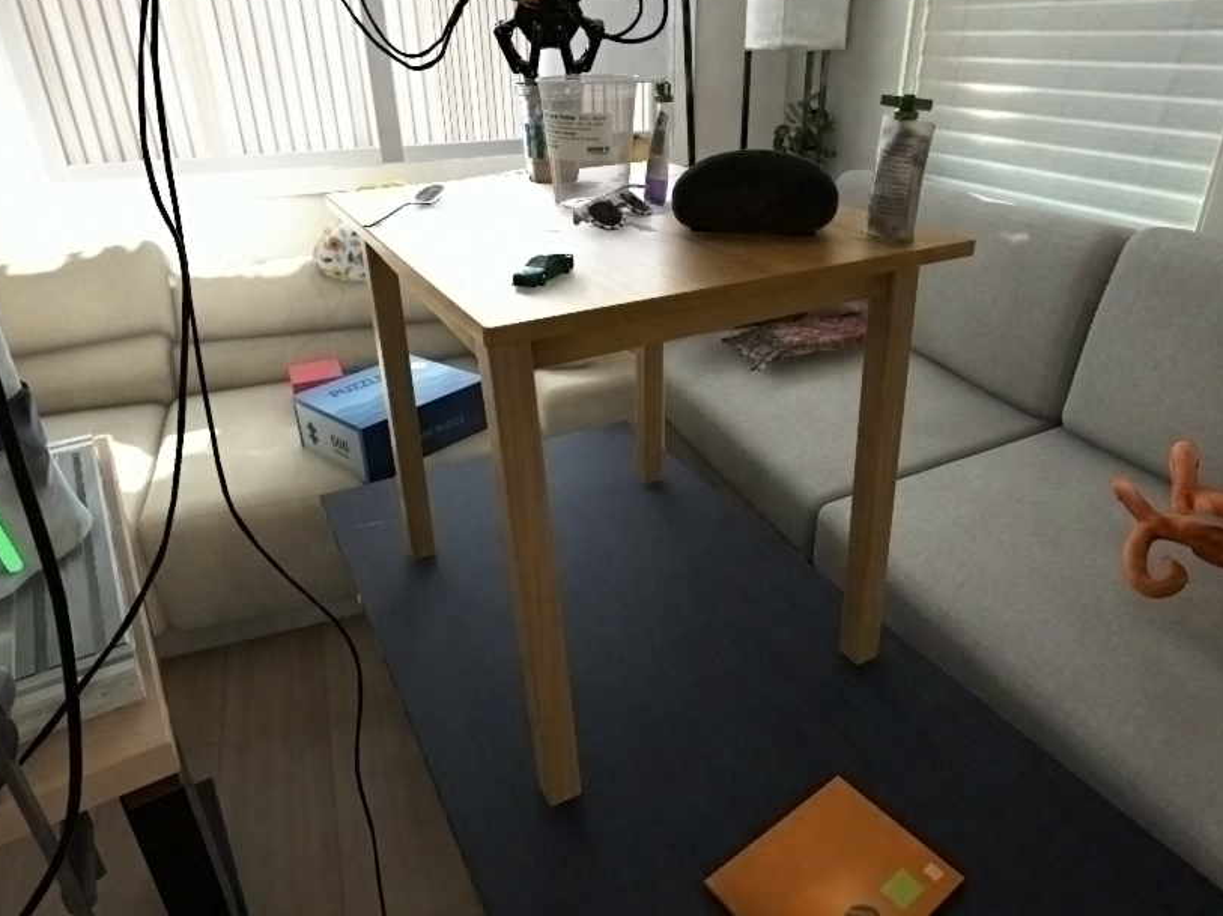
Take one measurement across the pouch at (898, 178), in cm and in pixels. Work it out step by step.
Physical span ≈ 10.8 cm
Edge pixels: (887, 240), (909, 120)
Apparent span = √((909 - 887)² + (240 - 120)²) = 122 px
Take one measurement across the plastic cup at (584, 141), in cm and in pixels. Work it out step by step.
Physical span ≈ 9.6 cm
Edge pixels: (547, 143), (633, 139)
Apparent span = √((633 - 547)² + (143 - 139)²) = 86 px
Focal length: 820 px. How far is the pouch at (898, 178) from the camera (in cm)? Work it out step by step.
Depth = focal length × physical span / apparent span = 820 × 10.8 / 122 = 72.6 cm
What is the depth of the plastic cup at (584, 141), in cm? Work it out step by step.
Depth = focal length × physical span / apparent span = 820 × 9.6 / 86 = 91.5 cm
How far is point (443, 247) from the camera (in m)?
0.80
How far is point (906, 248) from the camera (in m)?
0.77
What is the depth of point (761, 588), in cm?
117.6
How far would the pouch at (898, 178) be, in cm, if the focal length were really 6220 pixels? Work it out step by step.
Depth = focal length × physical span / apparent span = 6220 × 10.8 / 122 = 550.6 cm
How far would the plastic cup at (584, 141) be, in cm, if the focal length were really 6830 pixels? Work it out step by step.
Depth = focal length × physical span / apparent span = 6830 × 9.6 / 86 = 762.4 cm
